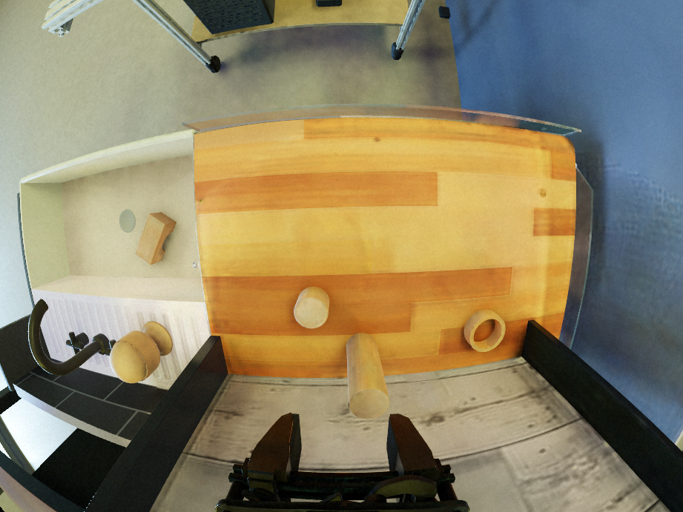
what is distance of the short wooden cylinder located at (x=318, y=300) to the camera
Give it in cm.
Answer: around 23.7cm
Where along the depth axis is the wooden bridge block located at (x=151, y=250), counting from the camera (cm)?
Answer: around 32.2cm
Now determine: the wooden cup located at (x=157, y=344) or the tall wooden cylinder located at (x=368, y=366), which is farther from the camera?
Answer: the wooden cup
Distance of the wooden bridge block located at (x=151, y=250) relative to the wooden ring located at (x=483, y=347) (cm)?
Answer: around 39.9cm
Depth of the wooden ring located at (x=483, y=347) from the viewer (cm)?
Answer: around 26.3cm
